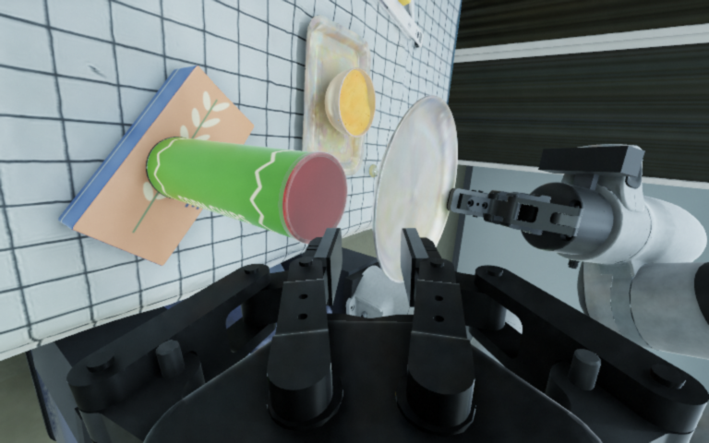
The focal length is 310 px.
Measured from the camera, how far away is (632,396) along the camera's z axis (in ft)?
0.210

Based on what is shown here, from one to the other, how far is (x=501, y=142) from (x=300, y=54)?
3.867 feet

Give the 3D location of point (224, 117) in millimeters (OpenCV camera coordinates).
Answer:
(-153, -122, 366)

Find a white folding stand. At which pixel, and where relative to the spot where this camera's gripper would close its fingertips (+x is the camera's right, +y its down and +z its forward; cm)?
(411, 27), offset (12.5, -47.1, 57.9)

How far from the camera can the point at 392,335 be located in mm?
79

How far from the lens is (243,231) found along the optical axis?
47.7 centimetres

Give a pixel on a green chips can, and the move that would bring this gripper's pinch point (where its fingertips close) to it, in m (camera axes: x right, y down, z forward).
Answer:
(189,166), offset (-0.149, -0.061, 0.113)

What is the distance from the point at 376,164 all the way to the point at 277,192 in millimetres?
570

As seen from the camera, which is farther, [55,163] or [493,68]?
[493,68]

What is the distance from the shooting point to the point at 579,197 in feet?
1.003

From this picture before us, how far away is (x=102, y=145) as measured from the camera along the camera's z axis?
12.45 inches

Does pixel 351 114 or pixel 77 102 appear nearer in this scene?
pixel 77 102

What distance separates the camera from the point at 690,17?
86.1cm

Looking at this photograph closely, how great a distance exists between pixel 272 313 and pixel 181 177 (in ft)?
0.707

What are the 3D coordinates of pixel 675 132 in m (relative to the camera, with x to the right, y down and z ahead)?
(1.088, -0.302, 1.057)

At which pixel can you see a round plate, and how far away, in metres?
(415, 177), 0.239 metres

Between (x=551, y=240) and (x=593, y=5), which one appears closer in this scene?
(x=551, y=240)

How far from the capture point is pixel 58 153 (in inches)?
11.48

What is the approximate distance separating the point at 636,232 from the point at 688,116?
3.644ft

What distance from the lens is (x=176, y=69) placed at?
0.352 metres
